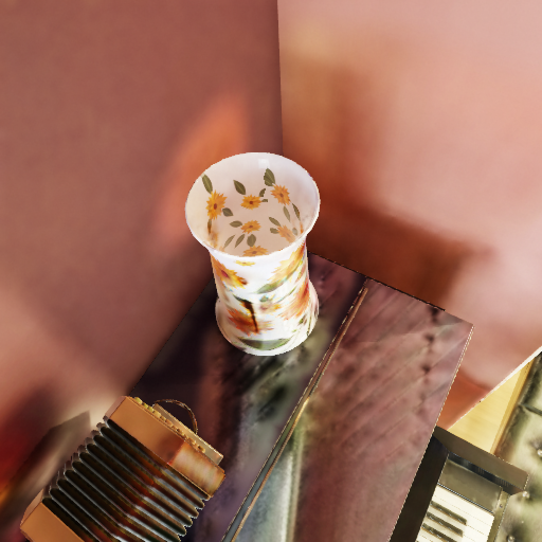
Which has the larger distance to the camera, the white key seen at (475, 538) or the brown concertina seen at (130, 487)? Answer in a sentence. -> Comparing the brown concertina seen at (130, 487) and the white key seen at (475, 538), the more distant object is the white key.
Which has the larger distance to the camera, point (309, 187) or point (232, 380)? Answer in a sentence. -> Comparing point (232, 380) and point (309, 187), the more distant object is point (232, 380).
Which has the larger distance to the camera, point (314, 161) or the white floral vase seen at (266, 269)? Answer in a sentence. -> Comparing the white floral vase seen at (266, 269) and point (314, 161), the more distant object is point (314, 161).
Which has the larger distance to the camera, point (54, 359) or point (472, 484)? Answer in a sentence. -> Comparing point (472, 484) and point (54, 359), the more distant object is point (472, 484).
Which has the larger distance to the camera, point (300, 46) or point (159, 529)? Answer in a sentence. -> Comparing point (159, 529) and point (300, 46), the more distant object is point (300, 46).
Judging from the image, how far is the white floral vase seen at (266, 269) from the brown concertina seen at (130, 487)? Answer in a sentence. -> The white floral vase seen at (266, 269) and the brown concertina seen at (130, 487) sit about 28.9 cm from each other.
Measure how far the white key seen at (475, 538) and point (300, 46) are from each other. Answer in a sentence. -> The actual distance between the white key seen at (475, 538) and point (300, 46) is close to 109.7 cm.
